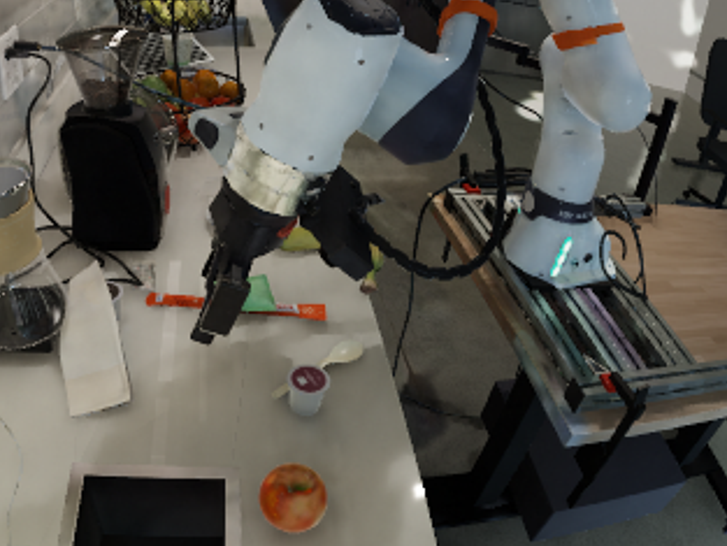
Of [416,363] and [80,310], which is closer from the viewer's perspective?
[80,310]

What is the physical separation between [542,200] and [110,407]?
0.71m

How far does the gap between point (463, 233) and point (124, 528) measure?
0.81 metres

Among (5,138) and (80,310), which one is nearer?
(80,310)

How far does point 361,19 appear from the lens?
0.40 metres

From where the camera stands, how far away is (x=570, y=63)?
80.1 centimetres

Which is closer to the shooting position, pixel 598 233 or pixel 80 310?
pixel 80 310

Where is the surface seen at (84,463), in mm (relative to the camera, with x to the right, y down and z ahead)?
(-296, 208, 575)

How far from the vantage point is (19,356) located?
2.238ft

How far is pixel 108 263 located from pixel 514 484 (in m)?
1.18

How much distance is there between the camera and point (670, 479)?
1.45m

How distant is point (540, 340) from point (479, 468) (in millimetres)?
680

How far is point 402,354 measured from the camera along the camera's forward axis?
82.30 inches

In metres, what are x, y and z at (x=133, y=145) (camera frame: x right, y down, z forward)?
(-0.324, -0.189, 0.806)

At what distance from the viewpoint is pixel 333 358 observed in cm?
77.1

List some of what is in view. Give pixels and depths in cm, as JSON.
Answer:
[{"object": "red yellow apple", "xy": [298, 486], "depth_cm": 54.1}, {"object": "glass coffee dripper", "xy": [8, 235], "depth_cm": 58.6}, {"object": "white napkin", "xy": [89, 361], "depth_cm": 68.2}, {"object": "black coffee grinder", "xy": [103, 187], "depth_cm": 82.2}]

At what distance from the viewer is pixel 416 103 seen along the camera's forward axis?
19.36 inches

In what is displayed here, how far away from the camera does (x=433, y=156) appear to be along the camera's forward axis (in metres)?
0.53
